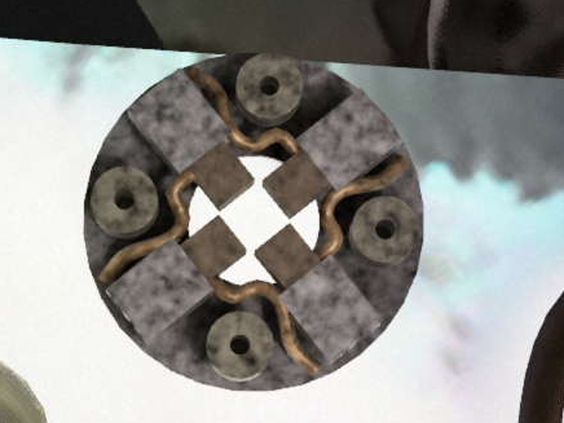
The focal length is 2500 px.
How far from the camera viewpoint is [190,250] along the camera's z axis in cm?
44.4

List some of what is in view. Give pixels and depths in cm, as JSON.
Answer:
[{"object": "dark brown hook", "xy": [560, 357], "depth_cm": 44.5}, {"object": "round grey-brown plate", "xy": [176, 153], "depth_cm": 44.5}]

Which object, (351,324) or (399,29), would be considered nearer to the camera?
(351,324)

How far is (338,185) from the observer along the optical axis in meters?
0.445

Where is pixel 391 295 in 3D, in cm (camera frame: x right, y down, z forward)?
(2.0, 1.5, 45.3)

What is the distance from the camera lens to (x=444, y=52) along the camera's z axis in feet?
3.686

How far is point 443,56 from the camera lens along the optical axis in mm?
1123

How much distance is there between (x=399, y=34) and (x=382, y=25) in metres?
0.012

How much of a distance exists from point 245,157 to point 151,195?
22mm

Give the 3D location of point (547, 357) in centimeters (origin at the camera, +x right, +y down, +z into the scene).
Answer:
(4.7, 2.6, 44.5)

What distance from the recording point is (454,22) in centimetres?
121.5

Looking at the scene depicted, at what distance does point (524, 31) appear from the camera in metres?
1.208

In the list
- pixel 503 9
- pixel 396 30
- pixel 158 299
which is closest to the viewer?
pixel 158 299

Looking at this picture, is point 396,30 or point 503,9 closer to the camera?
point 503,9

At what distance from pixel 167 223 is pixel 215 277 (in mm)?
16

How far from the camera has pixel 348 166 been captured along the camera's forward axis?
0.446 metres

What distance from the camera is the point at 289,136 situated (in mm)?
447

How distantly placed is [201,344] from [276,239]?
0.024m
